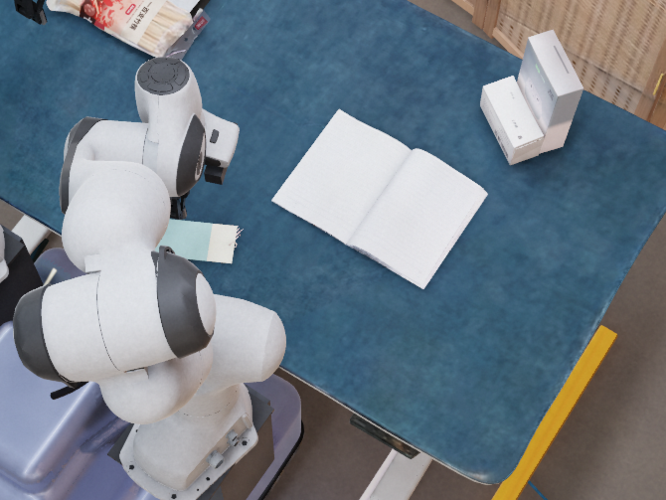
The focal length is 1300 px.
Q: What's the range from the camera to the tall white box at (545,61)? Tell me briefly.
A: About 2.08 metres.
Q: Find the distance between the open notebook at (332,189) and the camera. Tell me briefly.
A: About 2.18 metres.
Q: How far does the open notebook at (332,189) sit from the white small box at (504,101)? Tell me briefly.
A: About 0.33 metres apart.
